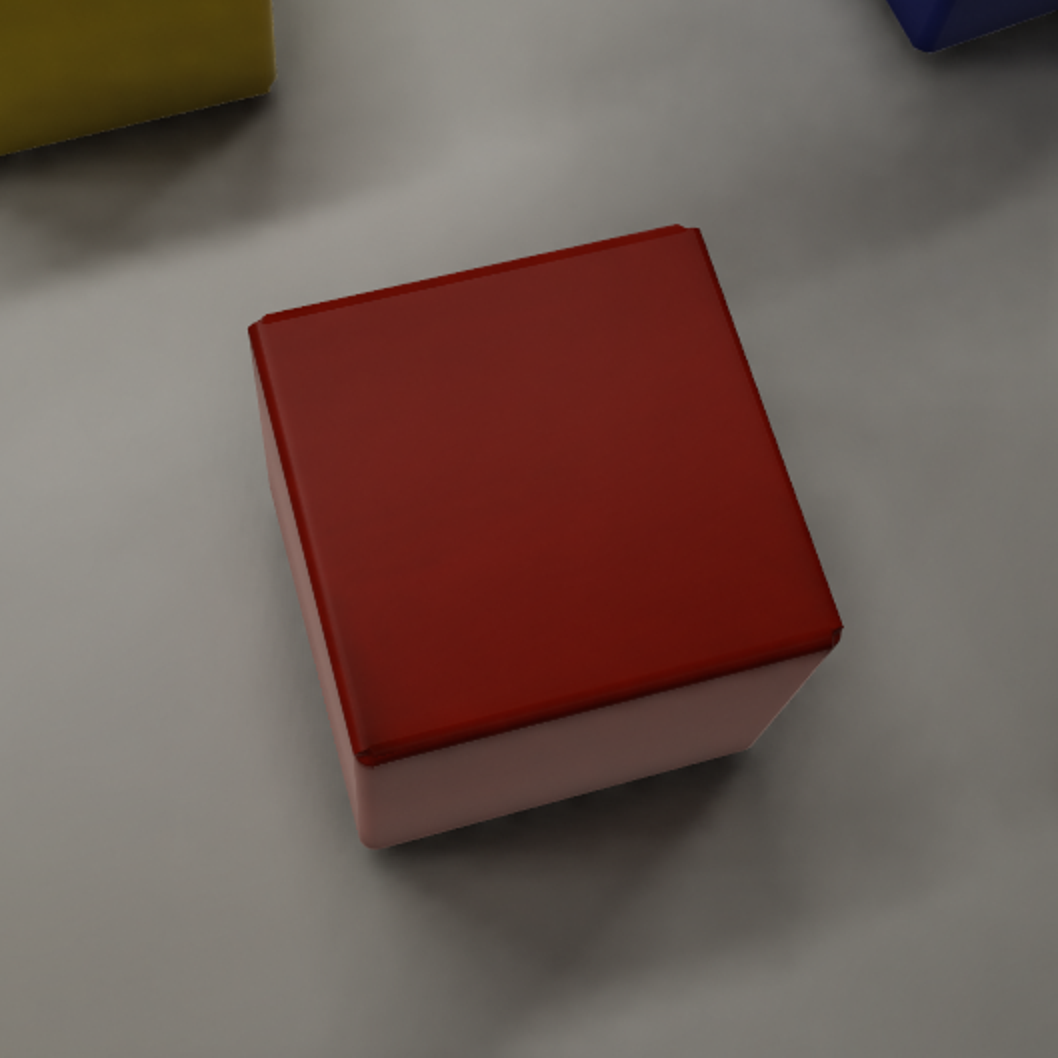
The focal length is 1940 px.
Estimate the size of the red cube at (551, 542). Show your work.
Physical span ≈ 6.2 cm
Edge pixels: (481, 266), (614, 785)
Span in the image = √((614 − 481)² + (785 − 266)²) = 536 px
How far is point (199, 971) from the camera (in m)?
0.22
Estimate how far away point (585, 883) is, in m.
0.23
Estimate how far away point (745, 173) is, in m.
0.27
